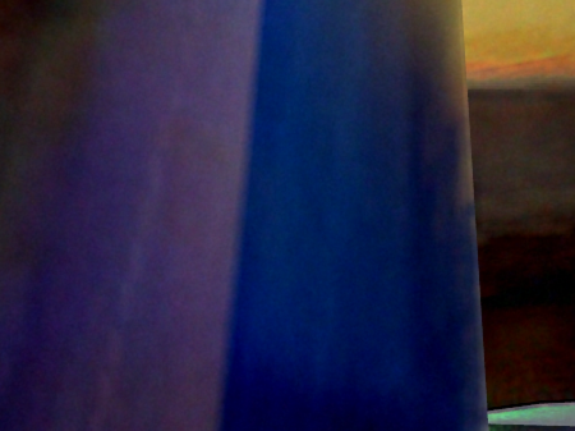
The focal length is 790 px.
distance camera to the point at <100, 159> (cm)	6.8
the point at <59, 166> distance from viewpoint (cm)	6.7
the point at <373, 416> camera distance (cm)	6.7
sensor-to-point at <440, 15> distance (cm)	10.7
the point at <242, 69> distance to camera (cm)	7.6
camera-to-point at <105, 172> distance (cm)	6.7
